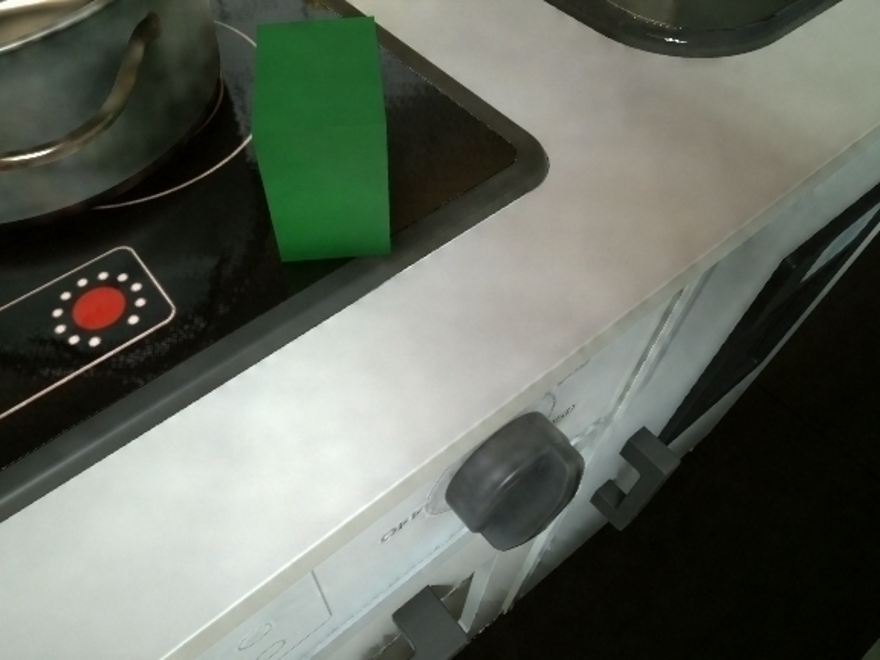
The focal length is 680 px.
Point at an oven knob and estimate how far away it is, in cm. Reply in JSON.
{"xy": [540, 474], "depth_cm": 19.1}
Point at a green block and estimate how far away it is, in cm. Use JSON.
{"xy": [333, 71], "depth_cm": 14.1}
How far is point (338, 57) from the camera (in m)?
0.144
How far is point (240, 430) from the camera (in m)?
0.142
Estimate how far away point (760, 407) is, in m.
0.748
